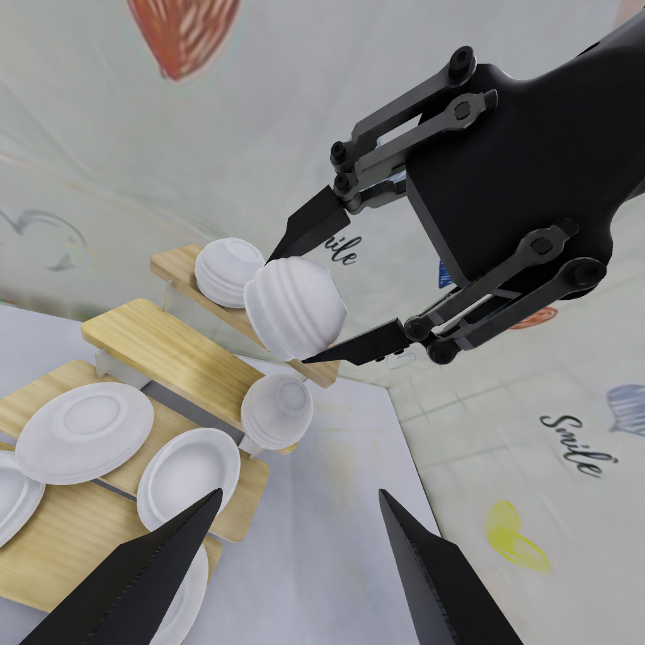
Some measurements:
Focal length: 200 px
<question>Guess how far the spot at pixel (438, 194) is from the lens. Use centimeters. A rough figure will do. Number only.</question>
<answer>8</answer>
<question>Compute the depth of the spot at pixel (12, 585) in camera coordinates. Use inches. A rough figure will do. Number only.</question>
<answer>5</answer>
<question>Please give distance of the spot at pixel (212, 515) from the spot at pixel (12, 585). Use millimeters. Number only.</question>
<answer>173</answer>
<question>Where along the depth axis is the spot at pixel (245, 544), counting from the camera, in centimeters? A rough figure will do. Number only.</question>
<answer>23</answer>
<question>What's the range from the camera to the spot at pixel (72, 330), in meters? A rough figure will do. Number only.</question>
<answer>0.26</answer>
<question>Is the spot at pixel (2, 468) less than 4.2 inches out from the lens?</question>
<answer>no</answer>
